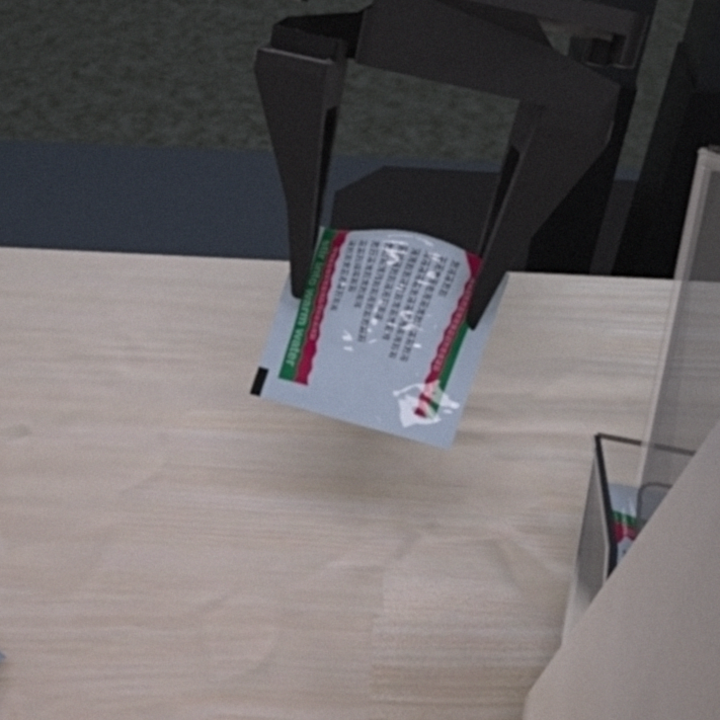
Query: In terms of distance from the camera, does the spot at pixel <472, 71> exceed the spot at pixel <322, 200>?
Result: no
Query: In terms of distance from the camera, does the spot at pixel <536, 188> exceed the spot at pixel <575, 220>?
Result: no
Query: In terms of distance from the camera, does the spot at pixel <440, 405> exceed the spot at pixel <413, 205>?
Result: no
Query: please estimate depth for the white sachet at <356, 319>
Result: 30.0 centimetres
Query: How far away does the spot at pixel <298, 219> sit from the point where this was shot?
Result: 28.7 centimetres
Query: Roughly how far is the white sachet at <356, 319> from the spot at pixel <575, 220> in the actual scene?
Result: 65.3 centimetres
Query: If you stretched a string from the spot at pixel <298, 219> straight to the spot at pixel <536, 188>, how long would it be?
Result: 7.0 centimetres
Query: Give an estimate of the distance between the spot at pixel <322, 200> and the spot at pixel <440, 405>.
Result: 7.7 centimetres
